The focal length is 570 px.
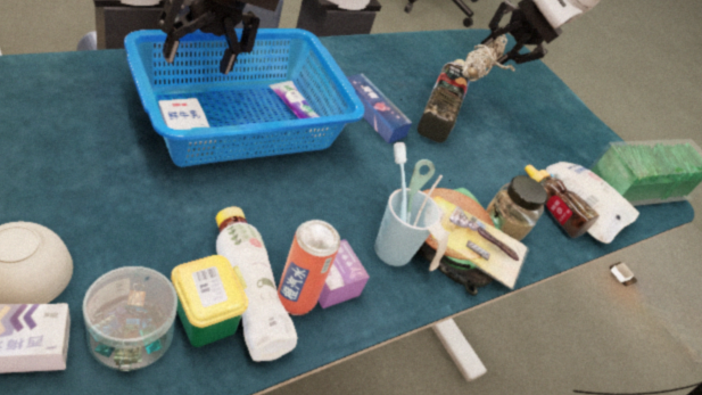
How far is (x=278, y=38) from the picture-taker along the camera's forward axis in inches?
41.72

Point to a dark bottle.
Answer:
(440, 128)

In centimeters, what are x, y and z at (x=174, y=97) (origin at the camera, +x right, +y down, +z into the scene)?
(-31.2, -17.7, 100.9)

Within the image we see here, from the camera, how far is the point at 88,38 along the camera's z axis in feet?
5.30

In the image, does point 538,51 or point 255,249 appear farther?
point 538,51

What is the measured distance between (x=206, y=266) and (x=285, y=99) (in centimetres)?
45.1

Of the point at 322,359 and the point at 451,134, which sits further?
the point at 451,134

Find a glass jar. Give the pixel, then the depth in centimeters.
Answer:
[519, 217], 93.7 centimeters

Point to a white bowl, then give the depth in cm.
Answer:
(14, 248), 67.3 cm

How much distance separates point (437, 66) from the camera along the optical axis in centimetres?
133.4

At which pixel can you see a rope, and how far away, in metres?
[482,62], 1.105 metres

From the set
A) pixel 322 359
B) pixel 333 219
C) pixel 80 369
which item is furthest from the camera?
pixel 333 219

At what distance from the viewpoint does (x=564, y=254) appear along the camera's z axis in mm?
1010

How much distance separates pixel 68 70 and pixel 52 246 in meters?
0.42

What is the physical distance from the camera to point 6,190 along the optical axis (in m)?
0.79

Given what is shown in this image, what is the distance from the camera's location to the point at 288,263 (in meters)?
0.72

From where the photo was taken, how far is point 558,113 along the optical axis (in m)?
1.34

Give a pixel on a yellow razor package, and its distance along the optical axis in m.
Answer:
(492, 243), 0.915 m

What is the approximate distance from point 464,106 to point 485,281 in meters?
0.49

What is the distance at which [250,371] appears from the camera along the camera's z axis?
2.331 ft

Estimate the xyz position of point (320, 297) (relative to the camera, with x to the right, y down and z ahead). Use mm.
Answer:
(-43, 139, 797)

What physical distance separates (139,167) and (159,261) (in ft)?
0.59

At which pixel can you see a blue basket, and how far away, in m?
(180, 139), 0.806 m
